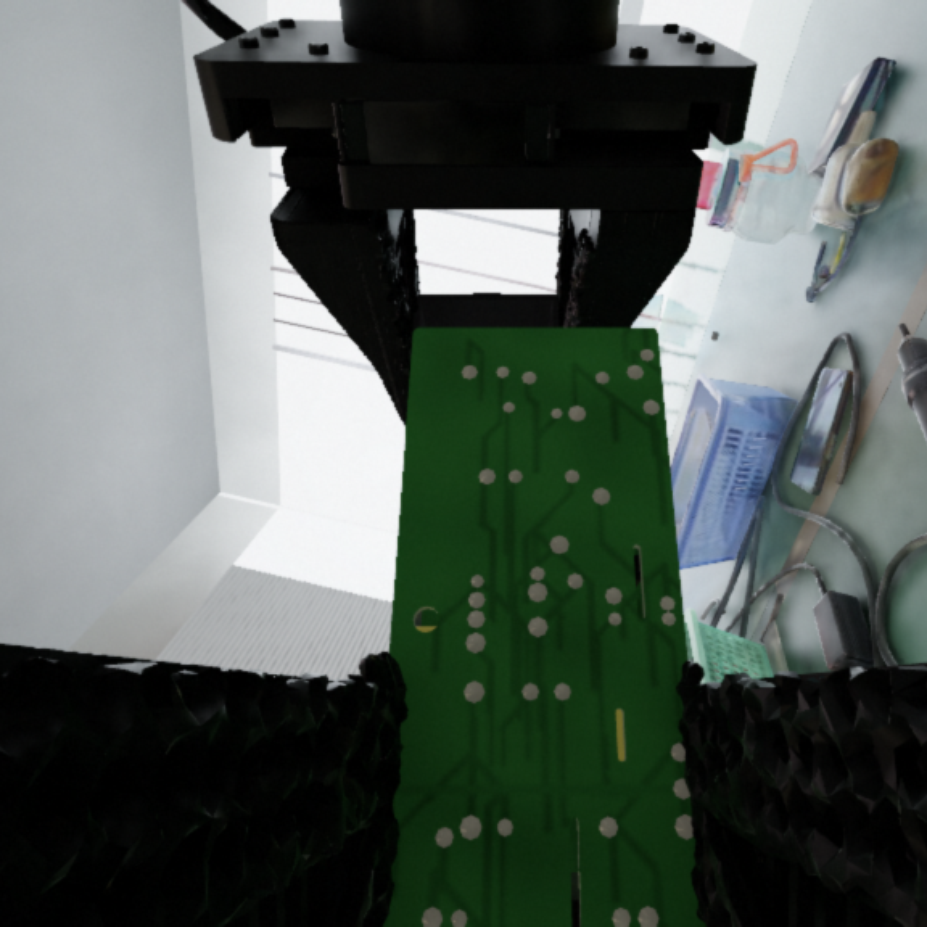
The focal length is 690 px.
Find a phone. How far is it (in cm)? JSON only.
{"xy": [839, 383], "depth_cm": 75.1}
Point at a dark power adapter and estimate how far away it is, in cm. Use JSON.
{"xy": [840, 617], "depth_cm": 59.5}
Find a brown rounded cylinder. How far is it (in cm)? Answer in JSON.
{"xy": [860, 198], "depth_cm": 76.9}
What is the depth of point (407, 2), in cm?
12.1
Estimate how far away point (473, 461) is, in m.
0.093
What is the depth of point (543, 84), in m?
0.124
